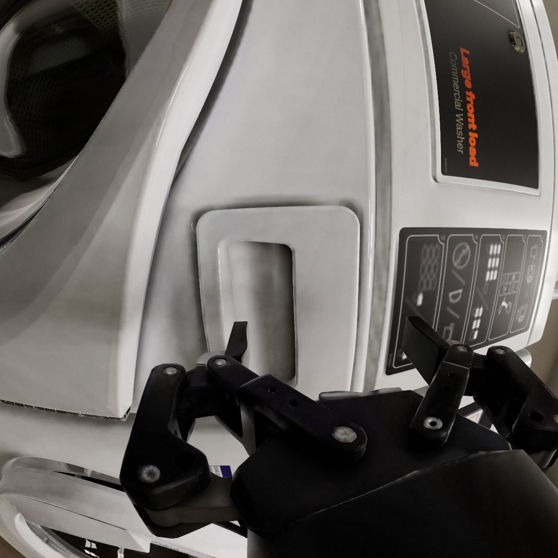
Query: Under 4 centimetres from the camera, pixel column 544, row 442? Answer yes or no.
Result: no
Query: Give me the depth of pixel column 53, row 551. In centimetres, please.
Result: 30 centimetres
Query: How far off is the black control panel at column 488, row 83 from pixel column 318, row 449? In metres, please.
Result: 0.26 metres
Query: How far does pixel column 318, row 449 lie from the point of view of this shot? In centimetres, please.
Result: 7 centimetres
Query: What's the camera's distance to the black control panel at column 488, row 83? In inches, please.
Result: 7 inches
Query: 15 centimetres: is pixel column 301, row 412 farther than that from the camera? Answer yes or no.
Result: no
